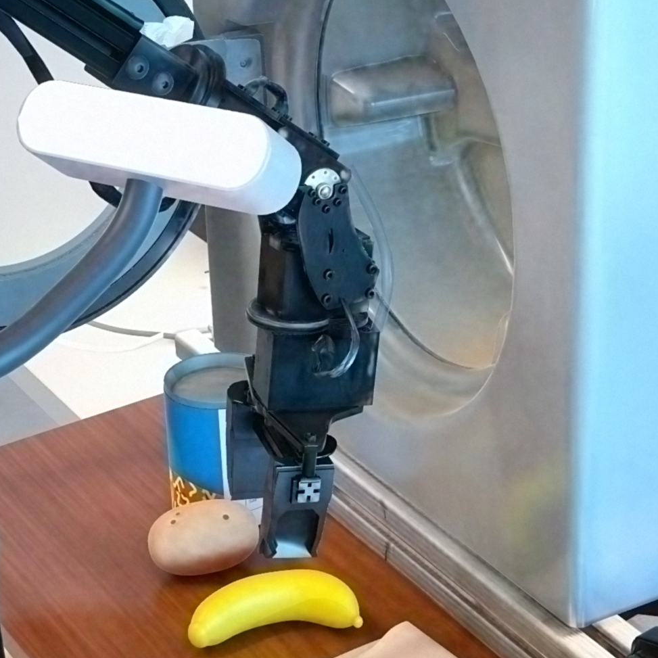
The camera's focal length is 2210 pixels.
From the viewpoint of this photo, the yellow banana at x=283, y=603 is 114 cm away.
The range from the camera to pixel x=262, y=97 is 124 cm.
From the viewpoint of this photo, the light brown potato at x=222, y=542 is 118 cm away.
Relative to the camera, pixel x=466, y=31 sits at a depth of 102 cm.
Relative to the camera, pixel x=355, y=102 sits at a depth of 124 cm.
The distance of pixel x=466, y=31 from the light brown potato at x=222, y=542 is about 32 cm.
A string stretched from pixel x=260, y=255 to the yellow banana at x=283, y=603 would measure 23 cm.
